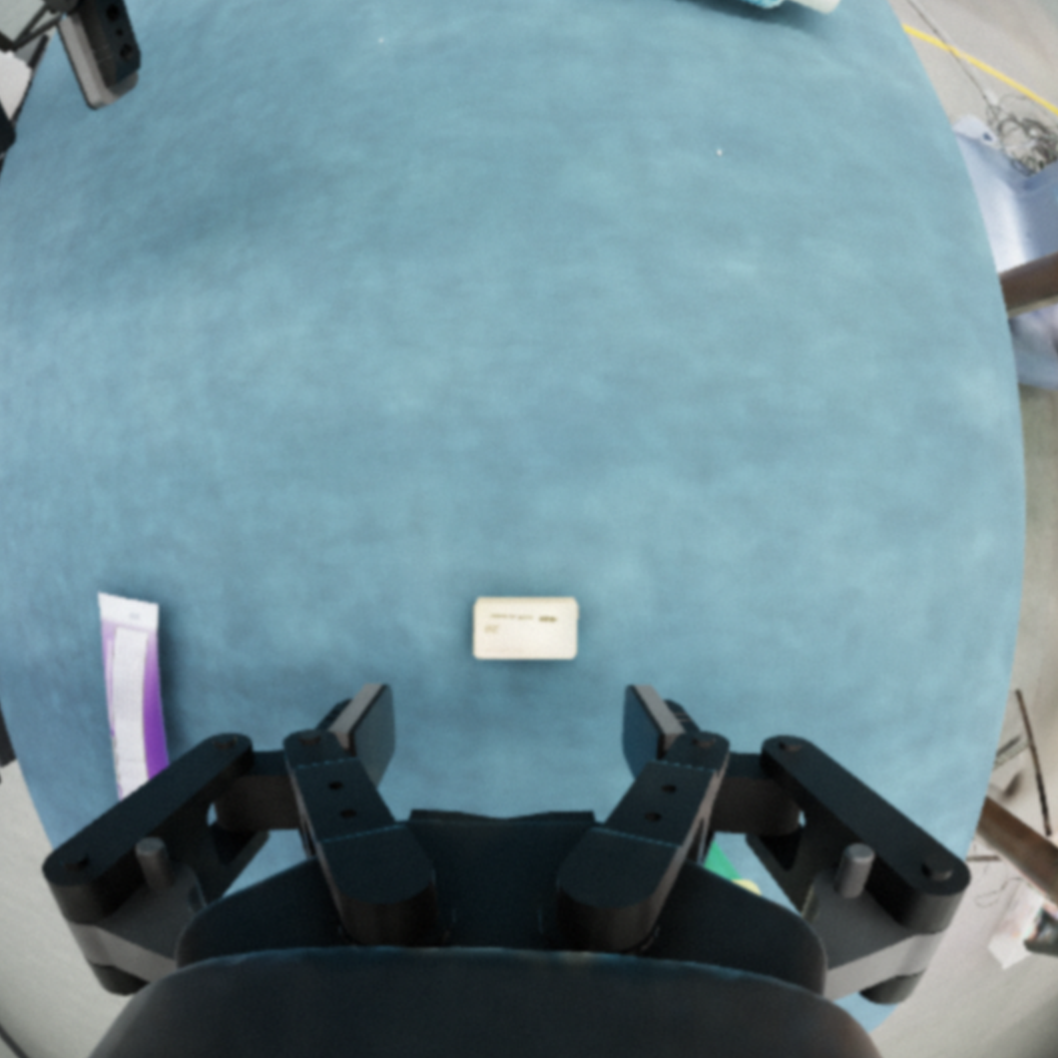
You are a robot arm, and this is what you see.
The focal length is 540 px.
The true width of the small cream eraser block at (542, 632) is 2.6 centimetres.
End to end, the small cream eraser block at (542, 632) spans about 4.3 centimetres.
